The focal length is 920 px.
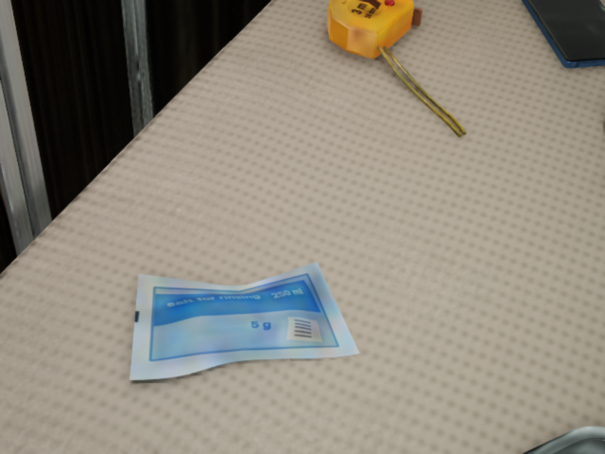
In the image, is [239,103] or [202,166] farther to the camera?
[239,103]

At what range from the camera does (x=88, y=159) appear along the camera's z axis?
1245 mm

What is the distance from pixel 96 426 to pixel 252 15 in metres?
1.183

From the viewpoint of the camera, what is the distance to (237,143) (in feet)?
2.431

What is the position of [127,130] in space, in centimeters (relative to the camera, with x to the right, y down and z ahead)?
(-30.0, -16.4, 157.8)

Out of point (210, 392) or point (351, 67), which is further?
point (351, 67)

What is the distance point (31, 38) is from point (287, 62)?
0.933 feet

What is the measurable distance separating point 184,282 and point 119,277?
0.150ft

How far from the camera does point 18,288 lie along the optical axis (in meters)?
0.622

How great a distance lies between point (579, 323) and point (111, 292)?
1.046 ft

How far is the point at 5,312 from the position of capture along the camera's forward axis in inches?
23.92

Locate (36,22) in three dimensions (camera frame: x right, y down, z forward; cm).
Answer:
(-27.1, -20.9, 94.1)

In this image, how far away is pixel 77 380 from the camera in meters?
0.573

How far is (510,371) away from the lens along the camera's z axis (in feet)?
1.956

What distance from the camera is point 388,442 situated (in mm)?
554

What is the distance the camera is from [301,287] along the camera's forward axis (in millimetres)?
632

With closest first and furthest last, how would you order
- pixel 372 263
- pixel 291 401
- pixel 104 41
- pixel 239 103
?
pixel 291 401, pixel 372 263, pixel 239 103, pixel 104 41

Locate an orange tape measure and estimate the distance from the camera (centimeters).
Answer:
(347,29), 82.1 centimeters
